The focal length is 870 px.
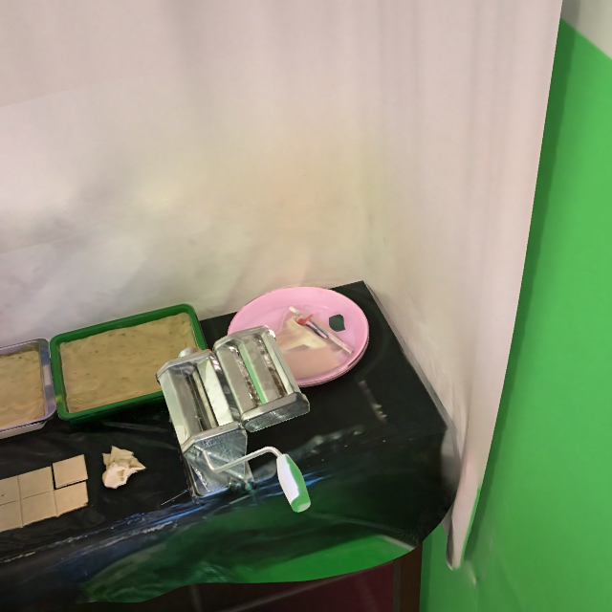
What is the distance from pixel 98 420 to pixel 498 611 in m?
0.75

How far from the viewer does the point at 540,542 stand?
1.19 metres

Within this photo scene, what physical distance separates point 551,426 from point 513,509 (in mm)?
246

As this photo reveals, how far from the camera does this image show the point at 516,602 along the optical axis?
134.9 centimetres

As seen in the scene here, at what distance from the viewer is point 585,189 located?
2.836ft

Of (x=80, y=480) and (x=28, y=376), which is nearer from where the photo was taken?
(x=80, y=480)

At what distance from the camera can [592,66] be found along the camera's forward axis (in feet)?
2.64

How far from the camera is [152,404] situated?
149.5cm

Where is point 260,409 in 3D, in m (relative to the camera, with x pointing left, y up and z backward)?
(0.068, -0.155, -1.295)

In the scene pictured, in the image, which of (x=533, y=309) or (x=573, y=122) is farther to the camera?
(x=533, y=309)

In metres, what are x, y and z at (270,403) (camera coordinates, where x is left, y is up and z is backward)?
(0.054, -0.146, -1.302)

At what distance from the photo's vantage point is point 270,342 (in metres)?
1.40

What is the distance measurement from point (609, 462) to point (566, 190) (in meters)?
0.30

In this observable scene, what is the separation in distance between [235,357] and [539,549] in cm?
54.3

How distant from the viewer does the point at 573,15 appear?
0.82 metres

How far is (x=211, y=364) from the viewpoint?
54.98 inches

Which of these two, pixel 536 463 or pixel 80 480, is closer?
pixel 536 463
